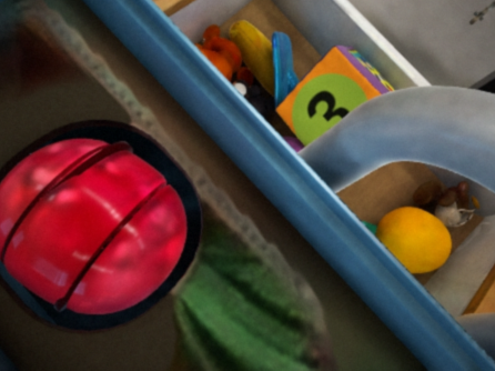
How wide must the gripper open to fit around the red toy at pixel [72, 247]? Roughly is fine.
approximately 5 centimeters

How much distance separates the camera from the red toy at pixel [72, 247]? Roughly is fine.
approximately 10 centimeters

